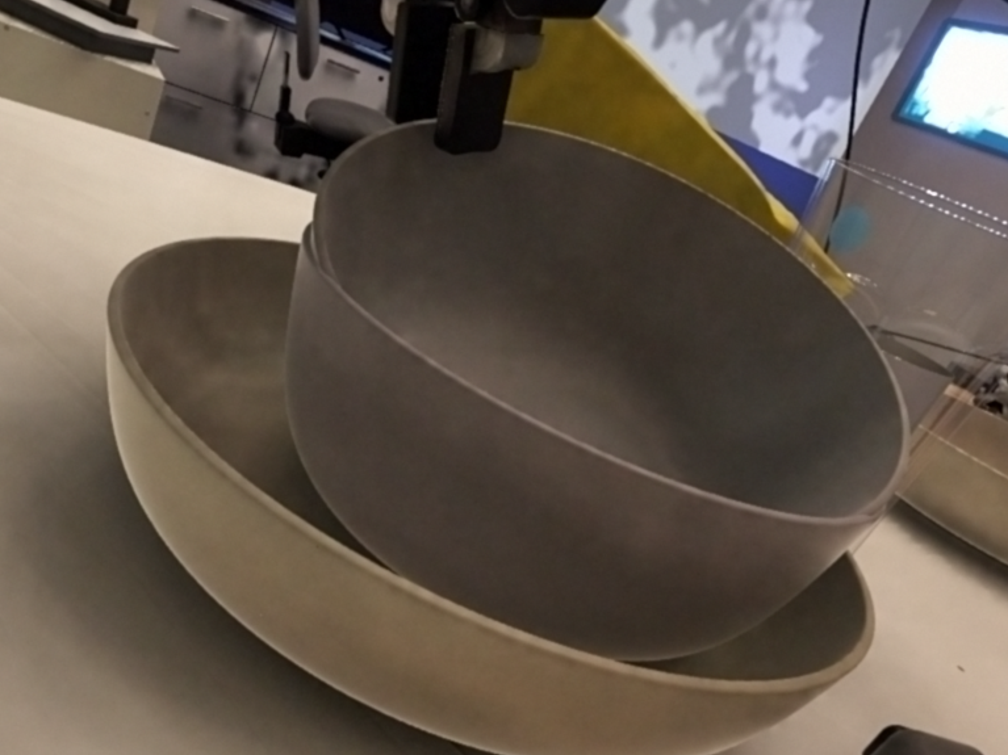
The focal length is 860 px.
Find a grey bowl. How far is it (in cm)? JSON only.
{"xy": [639, 549], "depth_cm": 17.5}
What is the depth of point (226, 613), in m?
0.20
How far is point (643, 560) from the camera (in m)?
0.18
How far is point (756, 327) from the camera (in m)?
0.29
